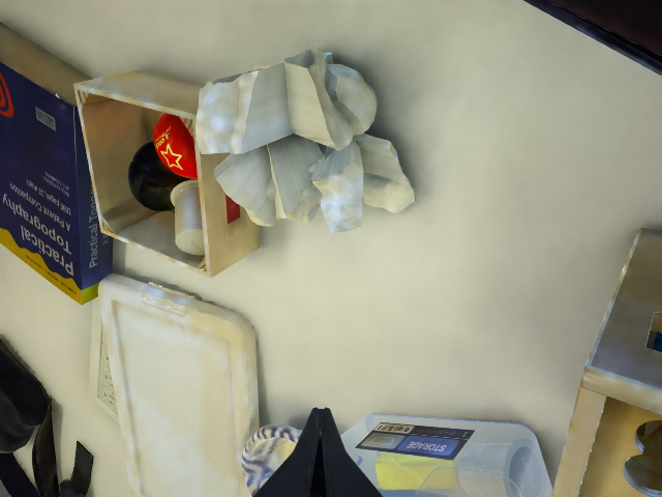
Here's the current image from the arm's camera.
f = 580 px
[request] For alignment with the spot at pixel (237, 318), what lateral step should the arm take? Round it.
[reply] 9cm to the left
[request] From the jaws, how far left or right is the spot at pixel (198, 380)? Round it.
[reply] 14cm to the left
[request] Should you shift left or right to be lined up with the spot at pixel (283, 82)?
[reply] Left
[request] Which horizontal and vertical shift centers the end effector on the crumpled paper located at (319, 139)? Round it.
[reply] 0cm to the left, 9cm up
[request] What's the approach-axis offset to the spot at pixel (237, 318) from the fingertips? Round it.
[reply] Around 34cm
[request] I want to know how far the spot at pixel (198, 380) is from the camera. Round it.
[reply] Around 60cm
